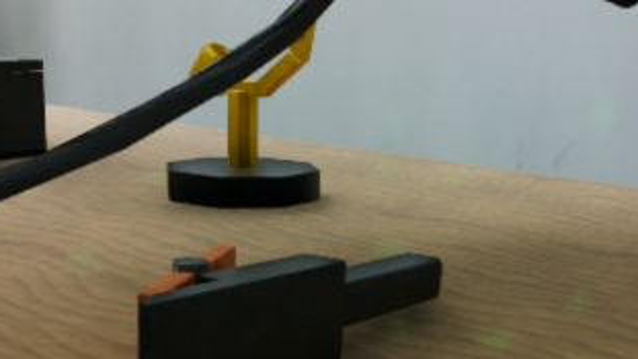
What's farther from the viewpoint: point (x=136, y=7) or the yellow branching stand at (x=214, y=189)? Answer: point (x=136, y=7)
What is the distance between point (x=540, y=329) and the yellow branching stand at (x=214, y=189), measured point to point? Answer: 137 mm
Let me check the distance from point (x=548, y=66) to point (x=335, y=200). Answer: 438 mm
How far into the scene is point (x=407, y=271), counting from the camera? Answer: 179 mm
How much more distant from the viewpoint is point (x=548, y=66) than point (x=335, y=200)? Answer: 399 mm
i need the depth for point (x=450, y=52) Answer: 782 mm
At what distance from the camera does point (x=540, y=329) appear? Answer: 181 mm
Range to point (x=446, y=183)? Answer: 362 mm
